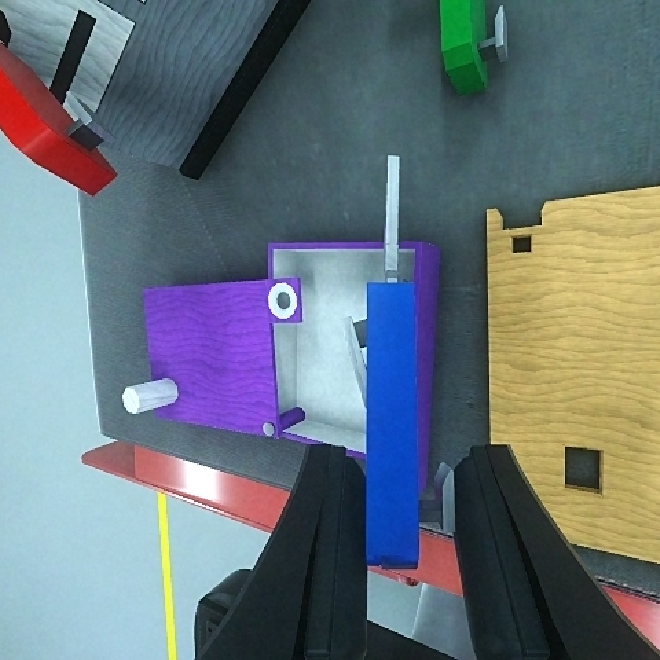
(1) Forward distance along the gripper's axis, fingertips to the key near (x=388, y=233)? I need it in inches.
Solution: 1.6
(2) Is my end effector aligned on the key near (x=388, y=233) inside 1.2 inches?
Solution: no
